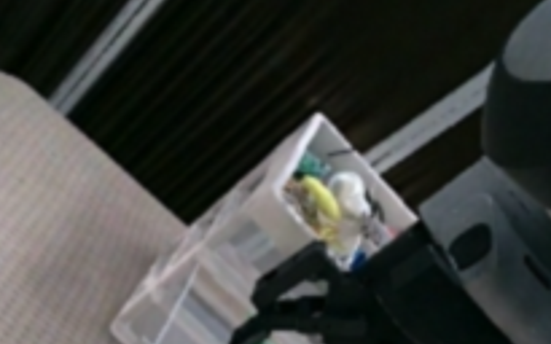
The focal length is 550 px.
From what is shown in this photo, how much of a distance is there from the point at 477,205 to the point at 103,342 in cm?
33.8

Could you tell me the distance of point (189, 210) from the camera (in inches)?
43.28

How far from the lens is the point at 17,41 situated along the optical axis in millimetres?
808

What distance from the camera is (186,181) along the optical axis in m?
1.05

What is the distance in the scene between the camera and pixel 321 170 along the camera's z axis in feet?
1.71

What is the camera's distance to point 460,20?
2.953ft

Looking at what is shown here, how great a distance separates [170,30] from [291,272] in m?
0.63

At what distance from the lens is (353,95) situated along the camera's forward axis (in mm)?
966

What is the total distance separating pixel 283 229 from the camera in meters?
0.42

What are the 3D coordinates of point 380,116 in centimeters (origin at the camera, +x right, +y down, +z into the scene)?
(17.6, -8.8, 99.0)

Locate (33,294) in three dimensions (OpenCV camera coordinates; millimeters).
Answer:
(-210, 107, 447)

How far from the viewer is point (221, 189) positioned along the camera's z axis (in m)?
1.07

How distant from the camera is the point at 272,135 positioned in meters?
1.00

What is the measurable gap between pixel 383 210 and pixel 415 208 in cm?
57.7

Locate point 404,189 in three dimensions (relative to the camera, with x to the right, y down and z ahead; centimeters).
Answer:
(24.0, 4.1, 107.1)

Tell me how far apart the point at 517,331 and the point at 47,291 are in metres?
0.38
